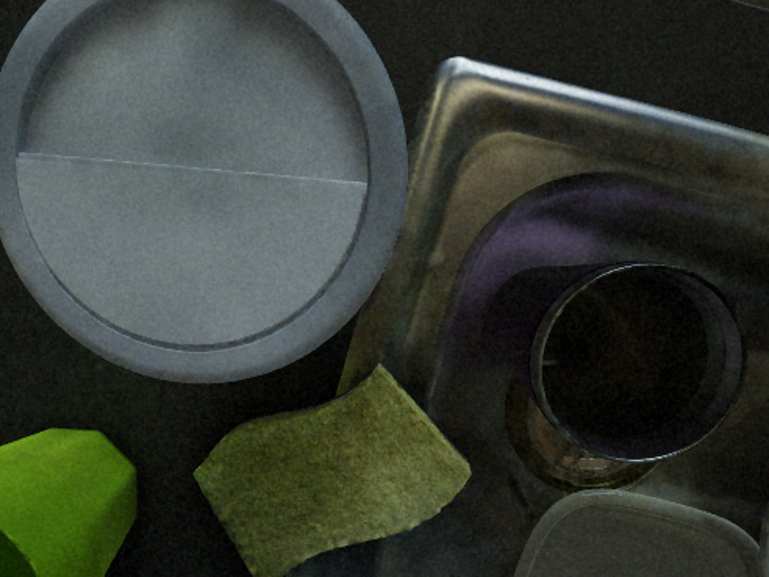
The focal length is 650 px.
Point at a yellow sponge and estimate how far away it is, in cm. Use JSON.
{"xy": [346, 498], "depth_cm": 29.2}
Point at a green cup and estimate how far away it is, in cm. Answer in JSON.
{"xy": [19, 565], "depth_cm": 30.0}
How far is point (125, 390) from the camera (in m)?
0.311
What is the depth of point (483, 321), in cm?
41.8
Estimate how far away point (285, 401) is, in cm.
30.7
